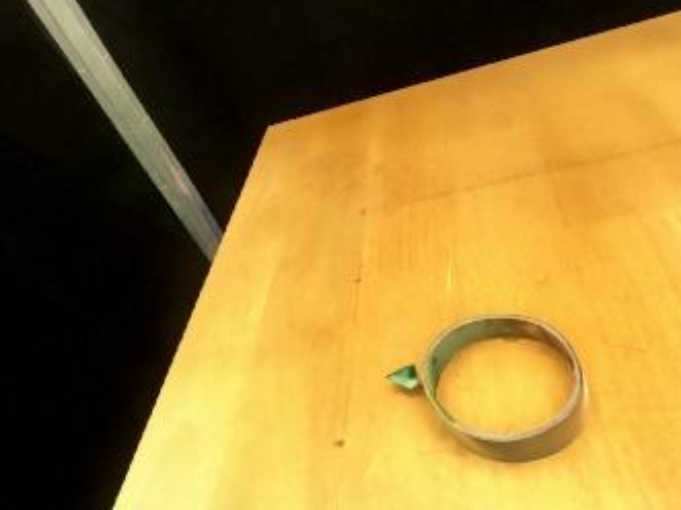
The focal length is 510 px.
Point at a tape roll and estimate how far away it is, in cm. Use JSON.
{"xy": [533, 439], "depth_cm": 24.2}
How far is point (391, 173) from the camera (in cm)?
48.7
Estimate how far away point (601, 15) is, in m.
0.634
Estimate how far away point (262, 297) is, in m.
0.423
